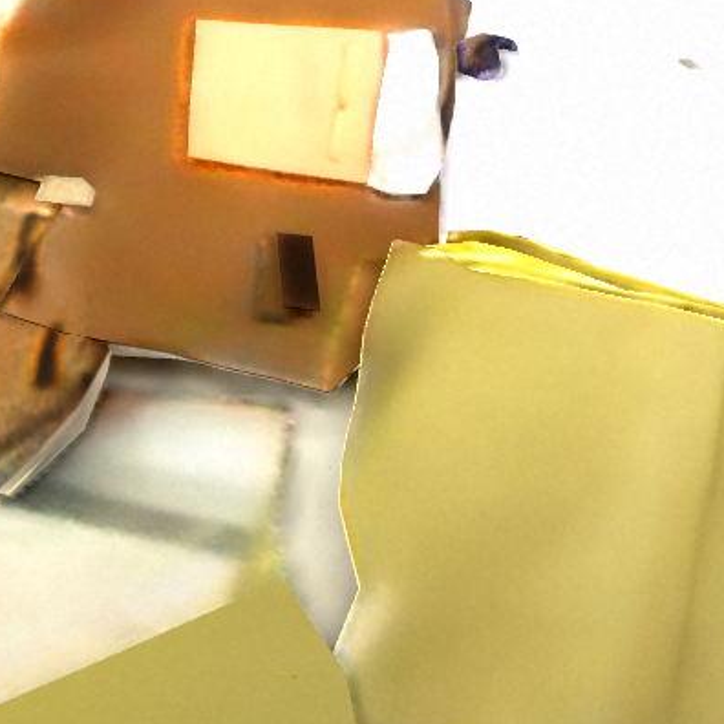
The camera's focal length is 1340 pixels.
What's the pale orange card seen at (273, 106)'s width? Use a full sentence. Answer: The pale orange card seen at (273, 106) measures 0.20 metres across.
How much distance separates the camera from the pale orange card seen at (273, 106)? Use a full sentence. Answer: The pale orange card seen at (273, 106) has a depth from the camera of 1.43 metres.
